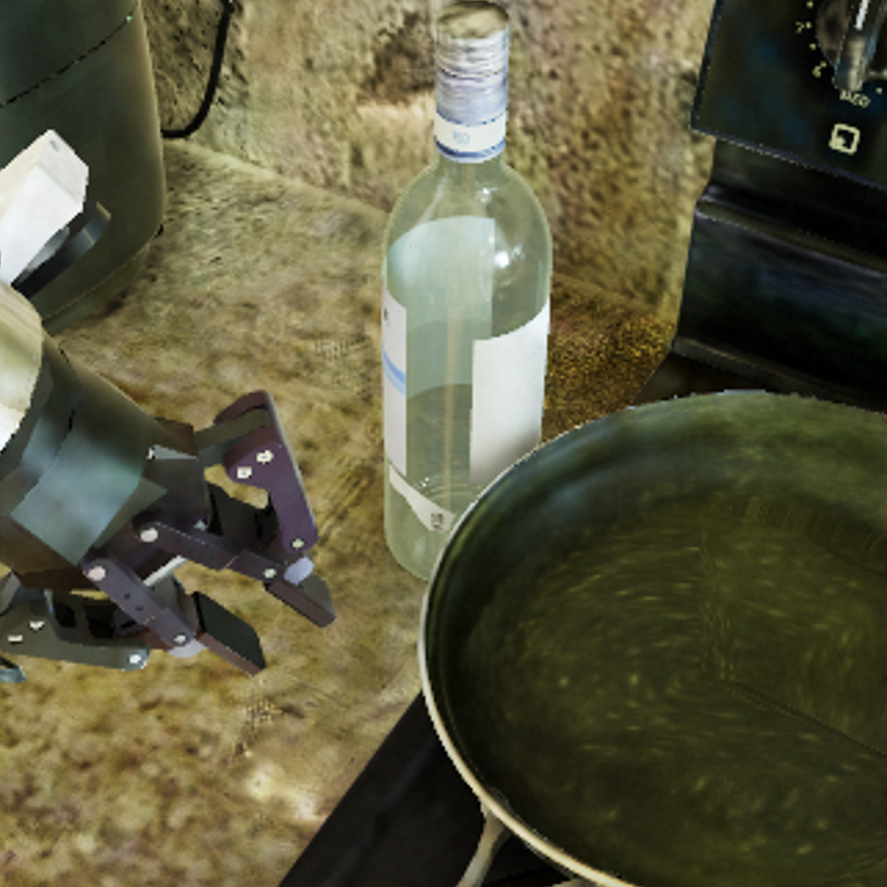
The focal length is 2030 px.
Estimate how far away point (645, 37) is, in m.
1.03
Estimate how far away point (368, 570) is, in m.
1.03
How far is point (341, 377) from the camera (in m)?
1.13
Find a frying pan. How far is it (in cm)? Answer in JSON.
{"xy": [816, 592], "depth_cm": 90.3}
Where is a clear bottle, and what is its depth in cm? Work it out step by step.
Pixel: (435, 247)
Endpoints: (381, 320), (549, 320)
Apparent span = 549 - 381 = 168 px
Actual span: about 7.5 cm
Depth = focal length * actual span / apparent span = 2030 * 7.5 / 168 = 90.6 cm
